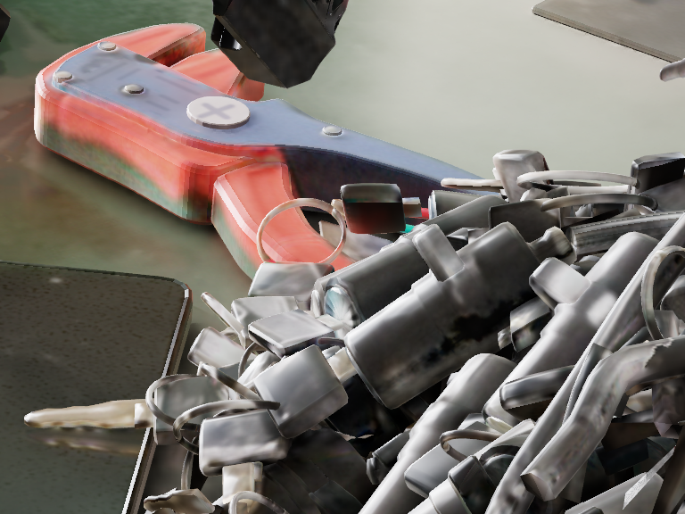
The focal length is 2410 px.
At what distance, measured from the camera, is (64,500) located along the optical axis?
57.5 cm

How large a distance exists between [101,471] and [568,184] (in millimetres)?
148

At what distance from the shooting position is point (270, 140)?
28.46 inches

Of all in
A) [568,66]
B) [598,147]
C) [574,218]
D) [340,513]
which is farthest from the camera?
[568,66]

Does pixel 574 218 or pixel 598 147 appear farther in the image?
pixel 598 147

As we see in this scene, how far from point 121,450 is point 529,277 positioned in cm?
12.5

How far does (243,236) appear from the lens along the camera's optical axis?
68.9 cm

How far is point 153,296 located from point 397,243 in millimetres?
91

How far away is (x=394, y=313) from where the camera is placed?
21.99 inches

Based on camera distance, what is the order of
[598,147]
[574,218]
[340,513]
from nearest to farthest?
[340,513] < [574,218] < [598,147]

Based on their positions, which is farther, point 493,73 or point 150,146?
point 493,73

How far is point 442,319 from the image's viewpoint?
55.3 cm

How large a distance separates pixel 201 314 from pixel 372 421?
0.121 m

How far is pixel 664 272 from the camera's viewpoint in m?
0.439

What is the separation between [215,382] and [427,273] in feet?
0.195

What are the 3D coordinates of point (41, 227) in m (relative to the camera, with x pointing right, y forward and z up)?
(-0.089, 0.713, 0.009)

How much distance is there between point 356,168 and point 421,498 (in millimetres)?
209

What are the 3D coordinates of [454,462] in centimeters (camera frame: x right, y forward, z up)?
(2.4, 51.5, -4.4)

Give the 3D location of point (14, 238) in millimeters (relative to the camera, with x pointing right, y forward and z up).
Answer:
(-96, 706, 5)

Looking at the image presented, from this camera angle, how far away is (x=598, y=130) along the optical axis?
0.804 metres

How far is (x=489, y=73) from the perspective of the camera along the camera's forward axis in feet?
2.742

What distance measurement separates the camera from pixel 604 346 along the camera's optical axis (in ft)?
1.429

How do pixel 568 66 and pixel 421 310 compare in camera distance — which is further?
pixel 568 66
